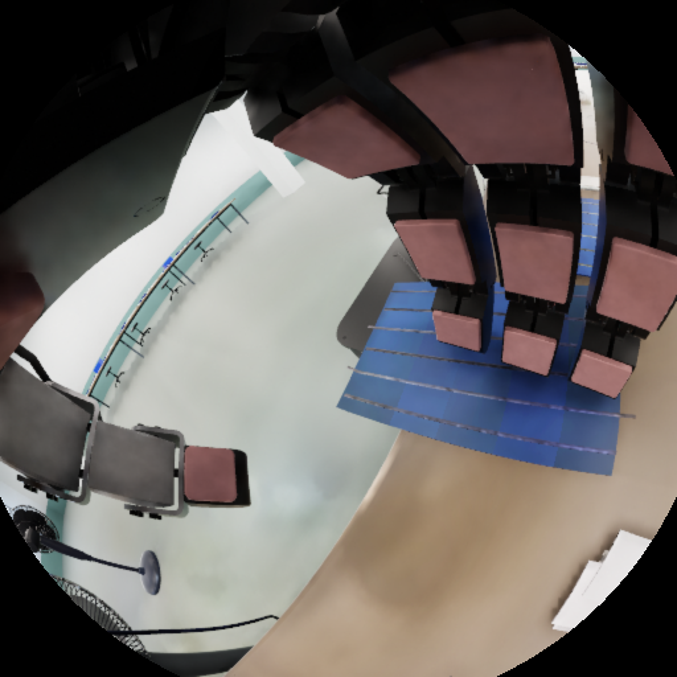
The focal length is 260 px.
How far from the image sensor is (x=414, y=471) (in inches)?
4.31

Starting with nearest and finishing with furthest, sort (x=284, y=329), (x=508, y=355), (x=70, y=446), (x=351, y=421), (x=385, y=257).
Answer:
(x=70, y=446)
(x=508, y=355)
(x=385, y=257)
(x=351, y=421)
(x=284, y=329)

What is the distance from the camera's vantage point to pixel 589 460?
0.204ft

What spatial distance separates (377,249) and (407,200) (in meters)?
1.73

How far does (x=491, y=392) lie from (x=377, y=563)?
10.0 centimetres

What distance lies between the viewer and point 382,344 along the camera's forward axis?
166 mm

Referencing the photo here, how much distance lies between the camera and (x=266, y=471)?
109.0 centimetres

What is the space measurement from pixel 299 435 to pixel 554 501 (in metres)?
1.16

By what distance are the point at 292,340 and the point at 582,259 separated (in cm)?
154.7

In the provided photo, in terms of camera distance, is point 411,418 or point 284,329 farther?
point 284,329

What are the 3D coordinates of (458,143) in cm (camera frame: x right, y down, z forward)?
(2.2, -3.6, 3.5)

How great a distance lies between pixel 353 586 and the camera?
0.275 ft

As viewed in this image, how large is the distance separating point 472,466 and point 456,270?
0.09 m

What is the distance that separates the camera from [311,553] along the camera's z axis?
0.73 meters

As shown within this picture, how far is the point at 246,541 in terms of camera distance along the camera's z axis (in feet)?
2.91

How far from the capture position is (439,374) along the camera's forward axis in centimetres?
13.1

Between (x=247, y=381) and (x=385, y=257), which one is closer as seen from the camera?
(x=385, y=257)

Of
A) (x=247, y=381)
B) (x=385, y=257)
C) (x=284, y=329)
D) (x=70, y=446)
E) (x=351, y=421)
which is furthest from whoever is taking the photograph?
(x=284, y=329)

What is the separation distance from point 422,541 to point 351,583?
0.04m

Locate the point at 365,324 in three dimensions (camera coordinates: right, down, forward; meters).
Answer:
(0.077, -0.039, 0.723)

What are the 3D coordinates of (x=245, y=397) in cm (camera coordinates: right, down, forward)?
(-58.8, 37.1, 152.3)

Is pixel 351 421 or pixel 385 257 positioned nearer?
pixel 385 257

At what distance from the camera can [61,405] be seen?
0.05 meters
